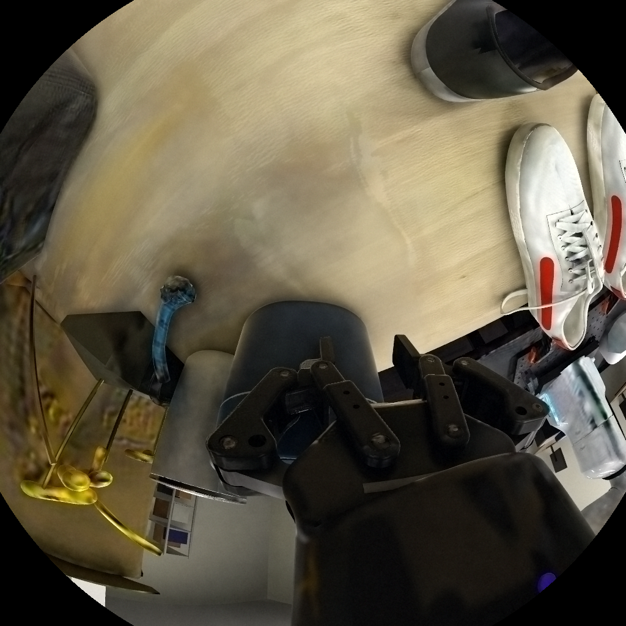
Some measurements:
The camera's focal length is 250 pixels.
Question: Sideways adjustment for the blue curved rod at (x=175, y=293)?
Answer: 152 mm left

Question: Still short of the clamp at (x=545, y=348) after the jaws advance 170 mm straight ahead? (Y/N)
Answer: N

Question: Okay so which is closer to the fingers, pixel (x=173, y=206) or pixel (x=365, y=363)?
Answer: pixel (x=365, y=363)

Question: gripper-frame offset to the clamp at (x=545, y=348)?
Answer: 333 mm right, 62 mm down, 87 mm forward

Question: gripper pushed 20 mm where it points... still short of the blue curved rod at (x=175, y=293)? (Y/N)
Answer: Y

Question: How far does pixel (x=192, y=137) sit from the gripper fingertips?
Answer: 192 mm

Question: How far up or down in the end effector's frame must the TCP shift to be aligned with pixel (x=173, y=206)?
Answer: 104 mm up

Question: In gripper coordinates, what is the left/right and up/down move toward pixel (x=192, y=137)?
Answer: 118 mm left, 150 mm up

